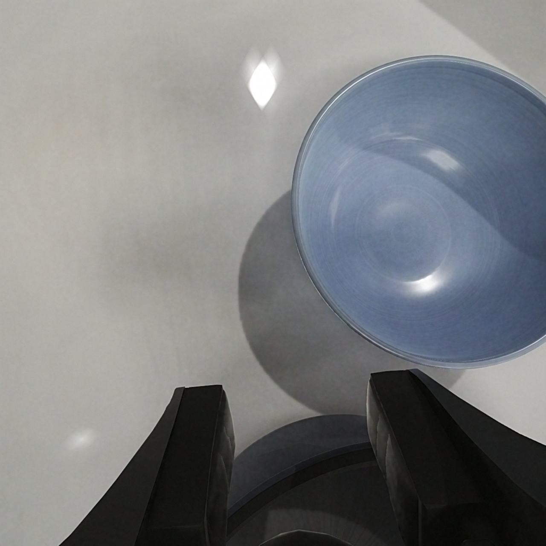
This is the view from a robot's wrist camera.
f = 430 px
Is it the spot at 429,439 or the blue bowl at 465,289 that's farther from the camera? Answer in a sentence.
The blue bowl at 465,289 sits farther back.
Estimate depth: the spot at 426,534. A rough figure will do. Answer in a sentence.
Its depth is about 8cm.
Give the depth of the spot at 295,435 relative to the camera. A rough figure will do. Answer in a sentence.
The spot at 295,435 sits about 18cm away.
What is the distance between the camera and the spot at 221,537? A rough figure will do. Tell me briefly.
Somewhere near 8cm.
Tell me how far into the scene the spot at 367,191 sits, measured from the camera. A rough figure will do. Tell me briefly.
23cm.
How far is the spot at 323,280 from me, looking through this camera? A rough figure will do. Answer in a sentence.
The camera is 20cm from the spot at 323,280.
